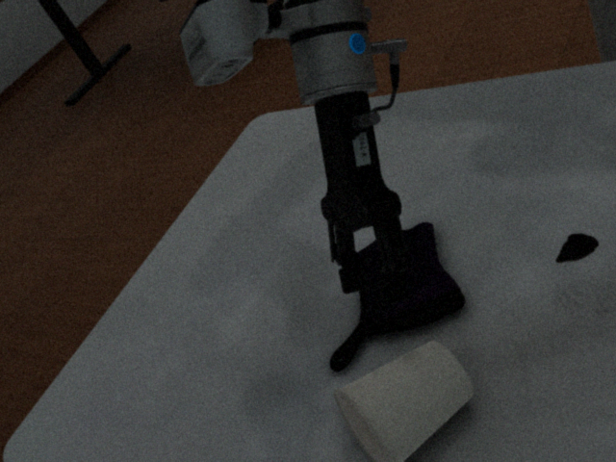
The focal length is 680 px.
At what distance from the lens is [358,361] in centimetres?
58.9

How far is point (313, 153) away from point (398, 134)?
0.120 meters

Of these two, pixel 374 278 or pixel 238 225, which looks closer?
pixel 374 278

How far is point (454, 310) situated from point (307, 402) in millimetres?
148

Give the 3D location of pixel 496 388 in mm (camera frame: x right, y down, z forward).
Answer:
(141, 118, 510)

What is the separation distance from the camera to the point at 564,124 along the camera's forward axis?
704mm

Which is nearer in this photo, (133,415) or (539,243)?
(539,243)

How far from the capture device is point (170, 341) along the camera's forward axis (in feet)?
2.386

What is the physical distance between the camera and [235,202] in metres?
0.884

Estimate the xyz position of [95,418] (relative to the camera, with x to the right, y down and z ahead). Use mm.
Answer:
(-216, 190, 688)

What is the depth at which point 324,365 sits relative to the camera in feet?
1.979

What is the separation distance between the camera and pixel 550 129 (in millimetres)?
708

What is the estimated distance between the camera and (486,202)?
0.668m

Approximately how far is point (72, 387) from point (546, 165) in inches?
21.75

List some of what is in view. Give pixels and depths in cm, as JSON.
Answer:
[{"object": "paper cup", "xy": [369, 411], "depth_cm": 46.1}]

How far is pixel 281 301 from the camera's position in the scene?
0.694 meters

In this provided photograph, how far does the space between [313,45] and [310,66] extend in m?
0.014

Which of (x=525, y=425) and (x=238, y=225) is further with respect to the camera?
(x=238, y=225)
